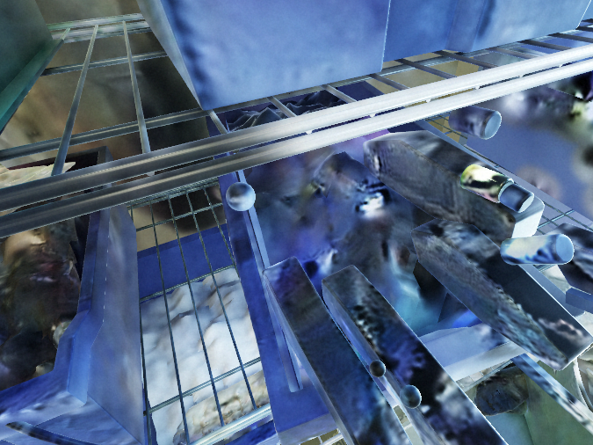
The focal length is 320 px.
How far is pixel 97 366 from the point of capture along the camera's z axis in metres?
0.199

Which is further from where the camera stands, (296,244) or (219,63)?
(296,244)

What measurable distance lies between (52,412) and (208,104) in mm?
159

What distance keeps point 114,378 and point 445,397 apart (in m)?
0.208

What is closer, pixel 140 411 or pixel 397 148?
pixel 397 148

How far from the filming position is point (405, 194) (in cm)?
20.3

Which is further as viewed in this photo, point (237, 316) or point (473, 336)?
point (237, 316)

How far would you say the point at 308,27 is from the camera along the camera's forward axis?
4.75 inches

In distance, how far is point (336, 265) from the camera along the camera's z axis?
216 millimetres

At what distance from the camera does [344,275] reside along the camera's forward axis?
0.162 metres

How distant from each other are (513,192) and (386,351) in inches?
3.22

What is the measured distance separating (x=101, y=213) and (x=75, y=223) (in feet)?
0.101

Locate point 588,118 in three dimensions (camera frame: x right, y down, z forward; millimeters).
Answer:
(323, -115, 338)

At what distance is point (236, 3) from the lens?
0.350ft

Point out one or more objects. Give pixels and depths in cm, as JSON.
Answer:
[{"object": "blue bin", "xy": [106, 402], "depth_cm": 19.7}]

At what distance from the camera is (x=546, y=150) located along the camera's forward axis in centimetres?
39.4

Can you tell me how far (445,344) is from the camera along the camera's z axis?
0.535ft

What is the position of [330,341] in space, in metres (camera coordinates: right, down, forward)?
(0.016, 0.054, 0.143)
